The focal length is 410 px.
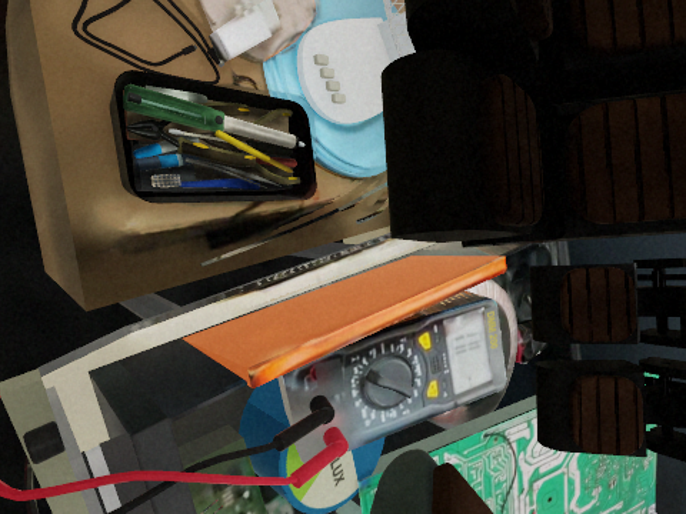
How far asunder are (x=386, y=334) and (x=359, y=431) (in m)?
0.055

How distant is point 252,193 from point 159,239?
115mm

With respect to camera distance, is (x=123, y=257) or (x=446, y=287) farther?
(x=123, y=257)

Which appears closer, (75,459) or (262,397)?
(75,459)

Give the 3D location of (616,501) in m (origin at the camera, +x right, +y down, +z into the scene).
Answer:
(0.247, 0.221, 0.343)

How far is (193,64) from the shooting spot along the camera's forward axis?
0.447 m

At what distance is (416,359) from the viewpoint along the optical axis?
23.1 cm

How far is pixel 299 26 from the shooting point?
0.472 metres

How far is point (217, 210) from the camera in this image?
1.560 ft

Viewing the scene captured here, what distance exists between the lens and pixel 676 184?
0.172 ft

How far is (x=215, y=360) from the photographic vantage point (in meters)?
0.203

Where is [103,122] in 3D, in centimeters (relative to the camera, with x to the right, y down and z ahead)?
(-22.1, -12.6, 40.2)

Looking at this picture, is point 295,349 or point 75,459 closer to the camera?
point 75,459

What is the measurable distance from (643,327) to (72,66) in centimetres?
64.9

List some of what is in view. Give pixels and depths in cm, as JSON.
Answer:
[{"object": "desoldering pump", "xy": [156, 104], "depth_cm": 37.7}, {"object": "black usb cord", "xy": [77, 17], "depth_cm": 38.1}, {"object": "orange rectangular panel", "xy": [365, 309], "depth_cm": 22.1}]

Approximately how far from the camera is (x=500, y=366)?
25.2 cm

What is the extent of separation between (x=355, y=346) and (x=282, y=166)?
11.80 inches

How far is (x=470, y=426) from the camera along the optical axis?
30.8cm
